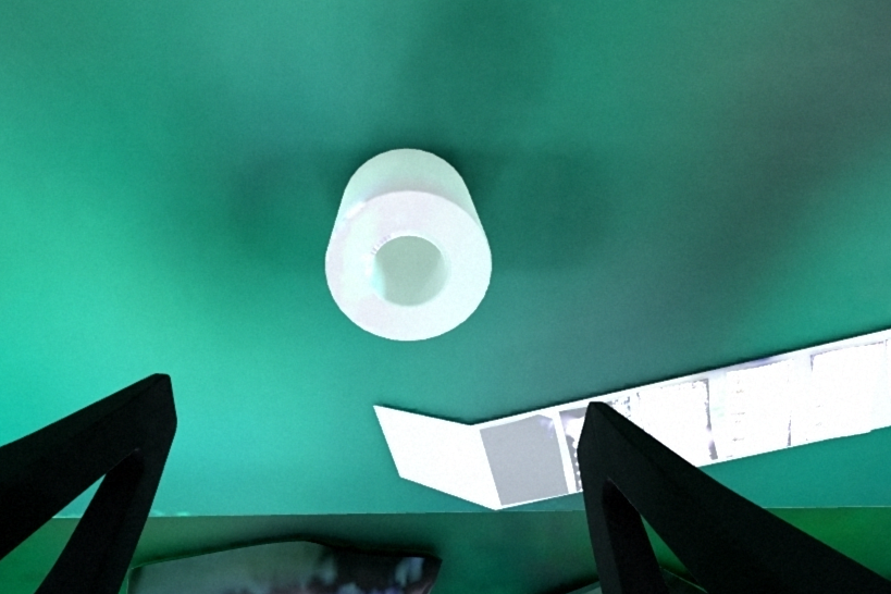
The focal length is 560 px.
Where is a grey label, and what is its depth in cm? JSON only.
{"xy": [531, 447], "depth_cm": 30.0}
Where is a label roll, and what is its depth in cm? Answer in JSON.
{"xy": [419, 206], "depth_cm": 18.7}
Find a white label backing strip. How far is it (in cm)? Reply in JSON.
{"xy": [465, 473], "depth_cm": 31.0}
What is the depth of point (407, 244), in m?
0.253
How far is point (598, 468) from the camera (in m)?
0.105
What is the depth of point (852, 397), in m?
0.290
